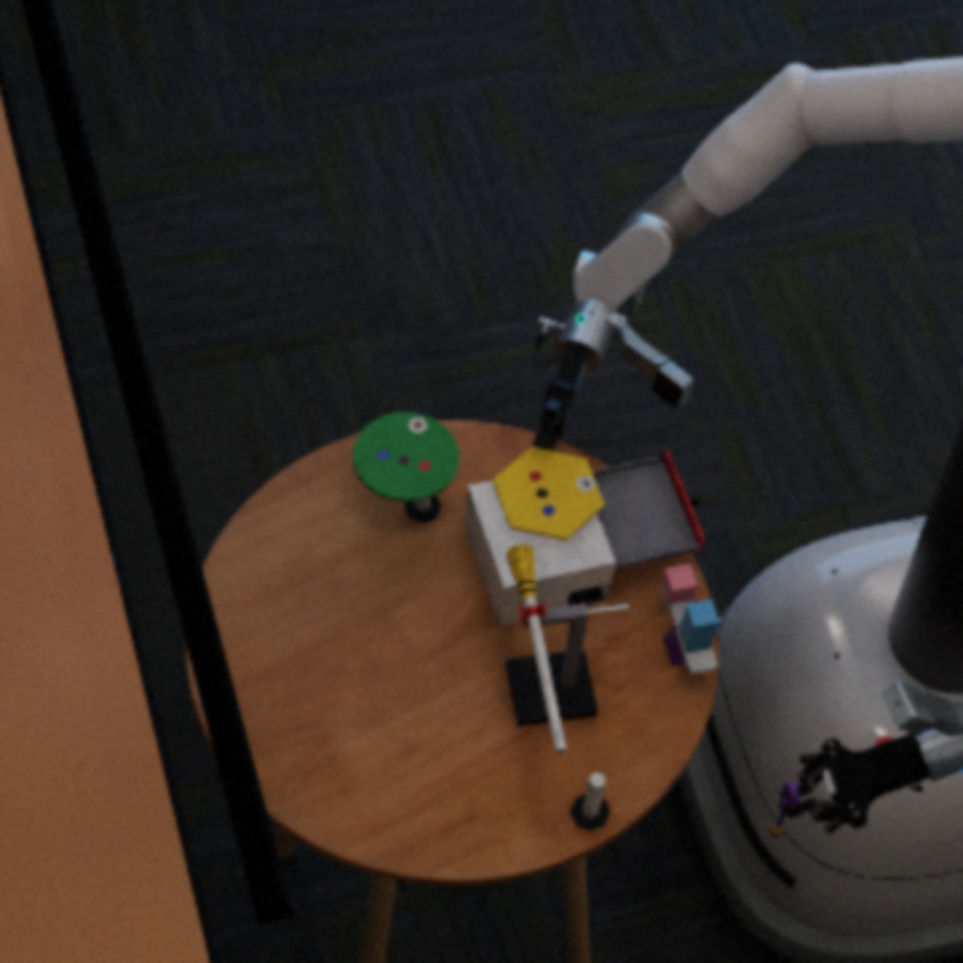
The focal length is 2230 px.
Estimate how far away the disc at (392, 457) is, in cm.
250.1
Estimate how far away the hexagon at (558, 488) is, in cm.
262.1
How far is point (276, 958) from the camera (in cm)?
307.3
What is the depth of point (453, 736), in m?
2.44
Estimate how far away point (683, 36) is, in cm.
419.2
